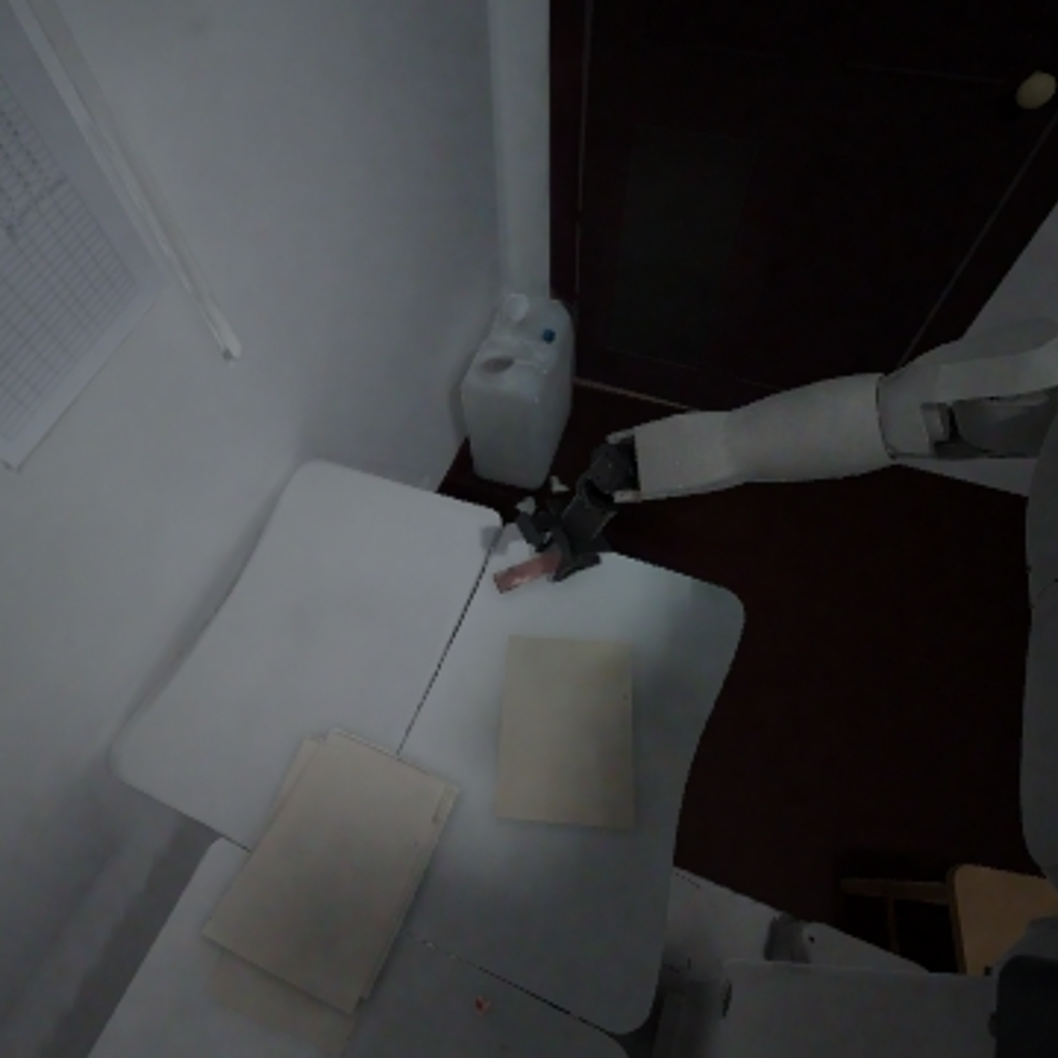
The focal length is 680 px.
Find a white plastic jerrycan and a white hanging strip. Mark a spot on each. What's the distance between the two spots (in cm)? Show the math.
White plastic jerrycan: at (524, 442), depth ≈ 180.8 cm
White hanging strip: at (60, 39), depth ≈ 63.6 cm
Gap in the image plane ≈ 56.2 cm
Depth gap = 180.8 - 63.6 = 117.2 cm
Straight-line distance = √(gap in the image plane² + depth gap²) = √(56.2² + 117.2²) = 130.0 cm
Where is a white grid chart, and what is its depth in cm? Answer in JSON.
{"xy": [27, 263], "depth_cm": 67.3}
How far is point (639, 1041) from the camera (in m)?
1.119
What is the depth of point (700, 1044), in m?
0.790
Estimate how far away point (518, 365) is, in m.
1.728
